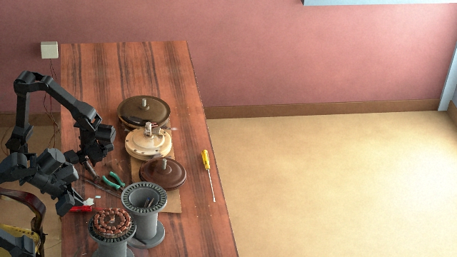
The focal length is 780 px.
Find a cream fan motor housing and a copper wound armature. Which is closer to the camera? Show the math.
Cream fan motor housing: at (148, 141), depth: about 309.5 cm
Copper wound armature: at (117, 224), depth: about 254.1 cm
Depths: 254.1 < 309.5
Closer: copper wound armature
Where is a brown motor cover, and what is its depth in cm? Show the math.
Location: (152, 172)
Edge pixels: (142, 164), (184, 181)
Span in the image = sqrt((184 - 142)^2 + (181 - 164)^2) = 45 px
Actual span: about 17.9 cm
Distance from the camera = focal length * actual span / span in the image = 780 * 17.9 / 45 = 310.3 cm
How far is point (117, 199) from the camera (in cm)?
291.6
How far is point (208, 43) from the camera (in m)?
4.28
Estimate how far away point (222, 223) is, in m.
2.86
